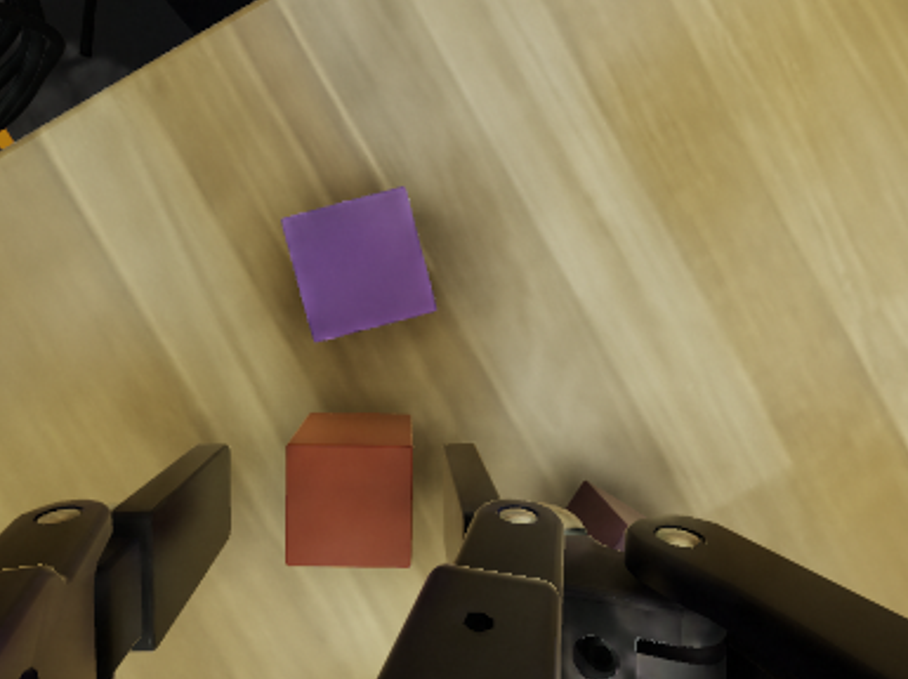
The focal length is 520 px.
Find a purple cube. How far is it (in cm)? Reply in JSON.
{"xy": [336, 258], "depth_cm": 10.1}
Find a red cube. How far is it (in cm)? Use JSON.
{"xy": [371, 505], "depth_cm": 10.2}
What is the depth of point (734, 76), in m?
0.124
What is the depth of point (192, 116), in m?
0.124
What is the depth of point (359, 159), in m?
0.125
